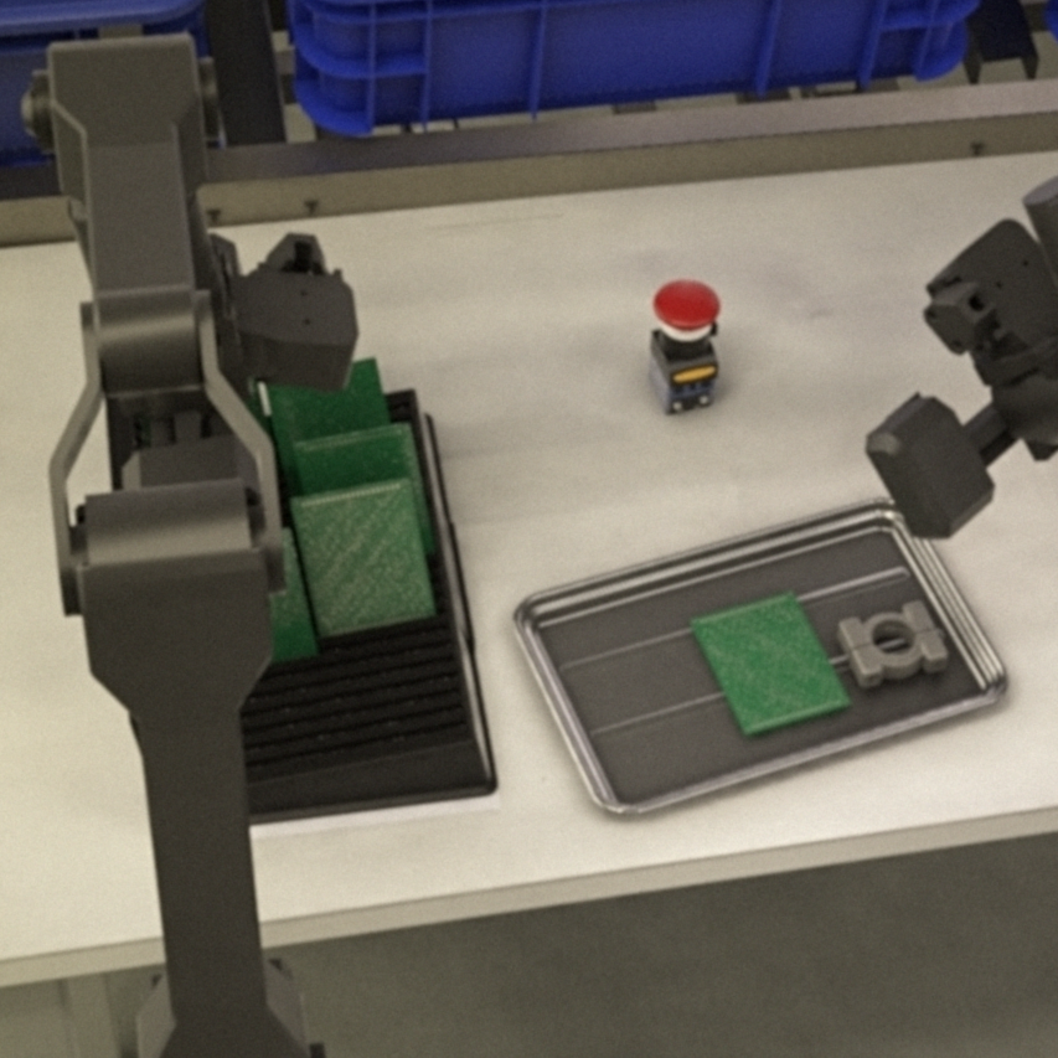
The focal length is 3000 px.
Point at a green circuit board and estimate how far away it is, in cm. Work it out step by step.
Location: (350, 599)
Edges: (305, 569), (421, 545)
Apparent size = √((421 - 305)² + (569 - 545)²) = 118 px
True size ≈ 6.0 cm
Depth = focal length · true size / apparent size = 3000 · 6.0 / 118 = 152.5 cm
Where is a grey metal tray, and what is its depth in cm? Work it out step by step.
Location: (634, 628)
Edges: (553, 713), (959, 587)
Apparent size = √((959 - 553)² + (713 - 587)²) = 425 px
True size ≈ 23.4 cm
Depth = focal length · true size / apparent size = 3000 · 23.4 / 425 = 165.2 cm
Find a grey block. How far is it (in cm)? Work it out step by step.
Location: (852, 638)
Edges: (847, 656), (937, 633)
Apparent size = √((937 - 847)² + (656 - 633)²) = 93 px
True size ≈ 5.0 cm
Depth = focal length · true size / apparent size = 3000 · 5.0 / 93 = 161.3 cm
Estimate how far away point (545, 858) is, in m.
1.502
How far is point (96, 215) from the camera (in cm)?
118.8
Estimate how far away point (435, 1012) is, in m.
2.417
